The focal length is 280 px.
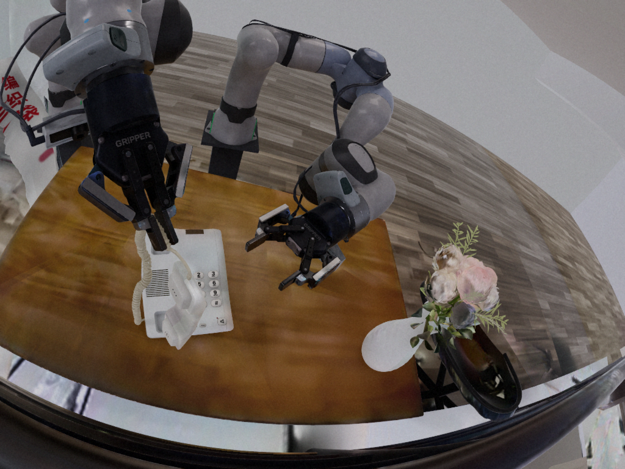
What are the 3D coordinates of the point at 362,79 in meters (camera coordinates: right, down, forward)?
(0.142, -0.442, 0.715)

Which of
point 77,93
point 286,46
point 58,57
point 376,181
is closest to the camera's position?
point 58,57

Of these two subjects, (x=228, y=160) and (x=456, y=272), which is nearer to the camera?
(x=456, y=272)

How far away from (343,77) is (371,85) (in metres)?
0.125

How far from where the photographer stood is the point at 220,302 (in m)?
0.500

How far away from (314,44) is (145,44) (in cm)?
63.6

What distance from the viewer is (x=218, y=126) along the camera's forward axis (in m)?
0.831

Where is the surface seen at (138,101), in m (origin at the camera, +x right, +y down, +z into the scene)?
(-0.155, -0.119, 0.201)

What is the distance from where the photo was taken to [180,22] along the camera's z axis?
0.863ft

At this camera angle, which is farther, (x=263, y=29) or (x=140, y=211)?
(x=263, y=29)

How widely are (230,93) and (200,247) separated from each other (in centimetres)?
49.5

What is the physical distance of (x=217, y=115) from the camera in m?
0.813

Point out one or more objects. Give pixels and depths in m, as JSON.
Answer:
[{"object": "flower bouquet", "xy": [470, 278], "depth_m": 0.370}, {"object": "coiled handset cord", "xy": [140, 234], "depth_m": 0.285}, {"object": "telephone handset", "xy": [189, 308], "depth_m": 0.283}]

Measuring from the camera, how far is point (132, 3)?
6.79 inches

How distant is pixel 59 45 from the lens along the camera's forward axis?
1.443 ft

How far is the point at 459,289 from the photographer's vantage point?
1.252 feet

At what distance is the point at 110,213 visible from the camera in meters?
0.215

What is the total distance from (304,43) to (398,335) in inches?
30.54
